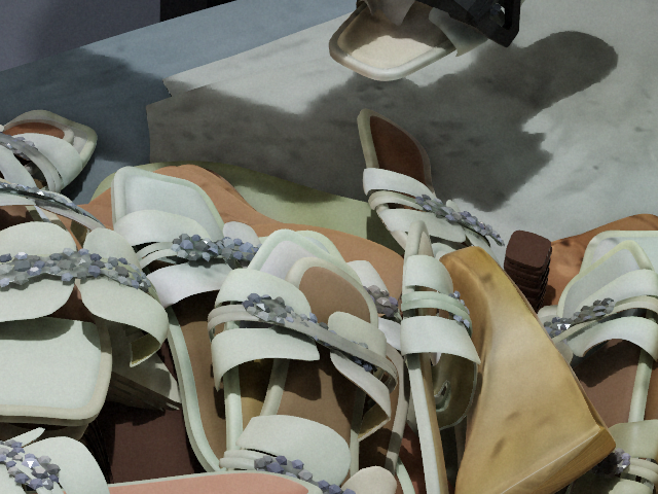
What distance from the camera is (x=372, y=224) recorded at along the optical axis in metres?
1.70

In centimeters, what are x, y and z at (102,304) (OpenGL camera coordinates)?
(-11.2, -2.8, -125.6)

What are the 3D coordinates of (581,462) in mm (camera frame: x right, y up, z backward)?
(129, -110, -1291)

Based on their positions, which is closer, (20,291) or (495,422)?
(20,291)

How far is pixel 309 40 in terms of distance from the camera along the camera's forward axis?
1857 millimetres

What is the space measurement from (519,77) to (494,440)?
566 mm

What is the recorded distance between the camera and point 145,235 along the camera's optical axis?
1344mm

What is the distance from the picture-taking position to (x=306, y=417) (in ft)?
4.15

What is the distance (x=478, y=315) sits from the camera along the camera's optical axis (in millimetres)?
1386

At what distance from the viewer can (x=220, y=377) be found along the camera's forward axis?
1.26m

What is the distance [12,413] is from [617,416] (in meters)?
0.36

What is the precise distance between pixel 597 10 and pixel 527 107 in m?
0.14

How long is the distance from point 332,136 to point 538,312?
270 mm

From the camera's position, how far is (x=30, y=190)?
1.33m

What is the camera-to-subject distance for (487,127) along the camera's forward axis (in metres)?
1.79

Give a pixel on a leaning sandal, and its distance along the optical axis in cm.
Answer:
(440, 336), 133.1 cm

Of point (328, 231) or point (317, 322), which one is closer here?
point (317, 322)

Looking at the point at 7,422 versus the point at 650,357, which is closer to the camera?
the point at 7,422
